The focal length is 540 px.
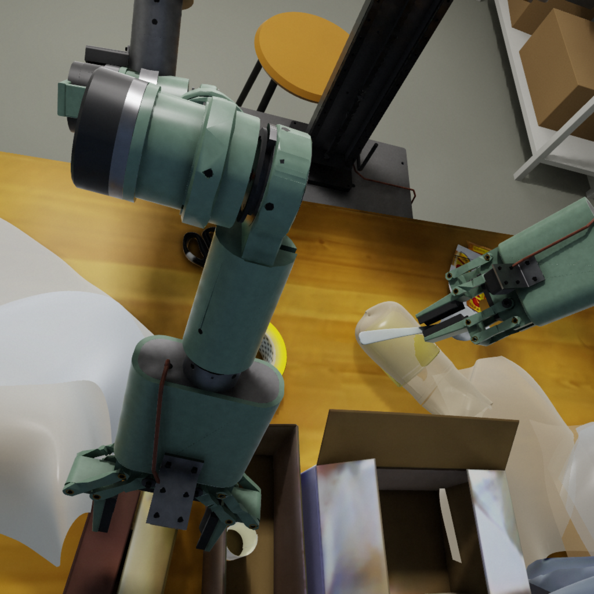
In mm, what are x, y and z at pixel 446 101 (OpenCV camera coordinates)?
(644, -841, 2338)

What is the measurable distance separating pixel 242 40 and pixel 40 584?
2.020 m

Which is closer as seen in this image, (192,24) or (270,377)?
(270,377)

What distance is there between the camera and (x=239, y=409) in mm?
343

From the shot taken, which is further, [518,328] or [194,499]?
[518,328]

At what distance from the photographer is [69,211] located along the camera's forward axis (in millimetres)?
742

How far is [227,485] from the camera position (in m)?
0.393

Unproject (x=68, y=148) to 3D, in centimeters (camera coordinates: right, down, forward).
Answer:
(-69.4, -45.1, 165.1)

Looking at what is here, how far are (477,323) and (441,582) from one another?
1.110 ft

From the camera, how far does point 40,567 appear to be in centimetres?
55.6

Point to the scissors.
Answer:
[206, 241]

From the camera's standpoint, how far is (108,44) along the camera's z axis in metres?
1.885

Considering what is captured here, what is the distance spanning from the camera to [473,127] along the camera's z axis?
2313 mm

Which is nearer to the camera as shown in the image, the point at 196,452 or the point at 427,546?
the point at 196,452

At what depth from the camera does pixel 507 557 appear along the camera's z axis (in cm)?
54.8

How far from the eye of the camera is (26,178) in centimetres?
74.3

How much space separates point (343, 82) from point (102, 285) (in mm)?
714

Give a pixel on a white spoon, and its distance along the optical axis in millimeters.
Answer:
[366, 337], 604 millimeters

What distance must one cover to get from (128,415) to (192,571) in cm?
33.1
